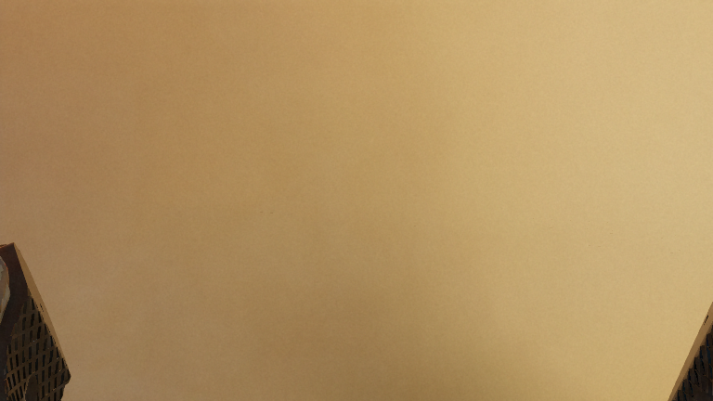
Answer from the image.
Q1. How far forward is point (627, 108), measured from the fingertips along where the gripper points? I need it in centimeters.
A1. About 12.2cm

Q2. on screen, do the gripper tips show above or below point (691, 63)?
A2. Below

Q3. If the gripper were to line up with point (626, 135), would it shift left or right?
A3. Right

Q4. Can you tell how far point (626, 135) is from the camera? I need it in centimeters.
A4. About 26.2cm

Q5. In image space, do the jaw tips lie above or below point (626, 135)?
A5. Below

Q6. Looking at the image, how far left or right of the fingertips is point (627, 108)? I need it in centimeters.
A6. Right 9.3cm

